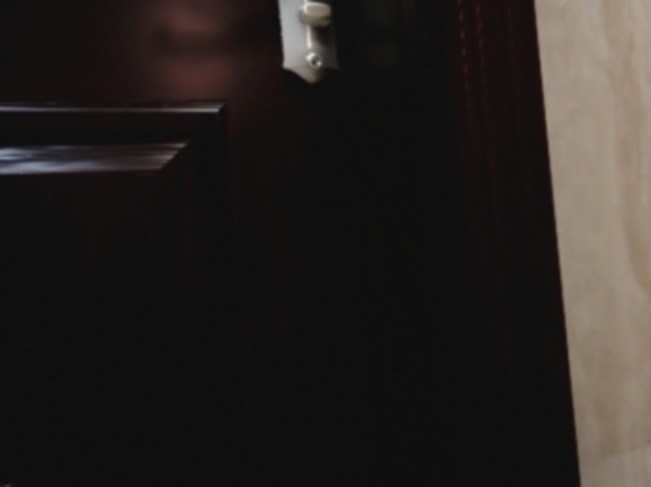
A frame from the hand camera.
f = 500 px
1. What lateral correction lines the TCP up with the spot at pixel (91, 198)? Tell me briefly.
Something like 7.5 inches left.
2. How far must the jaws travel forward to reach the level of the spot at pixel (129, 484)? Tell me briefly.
Around 10.6 inches to go.
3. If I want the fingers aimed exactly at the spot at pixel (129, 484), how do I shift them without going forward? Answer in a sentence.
Adjust 6.3 inches left and 6.4 inches down.
